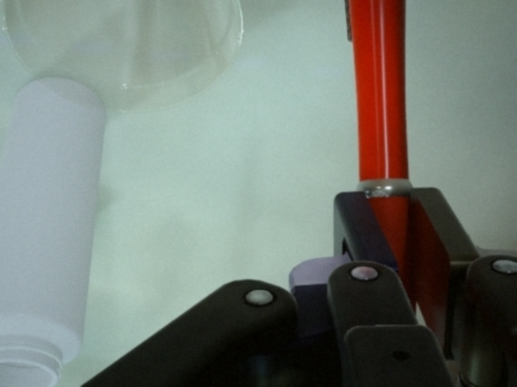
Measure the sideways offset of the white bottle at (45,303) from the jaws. left 115 mm
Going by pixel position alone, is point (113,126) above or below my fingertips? above
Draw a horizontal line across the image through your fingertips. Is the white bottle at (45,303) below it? yes
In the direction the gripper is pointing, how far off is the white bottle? 126 mm
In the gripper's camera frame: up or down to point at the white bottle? down
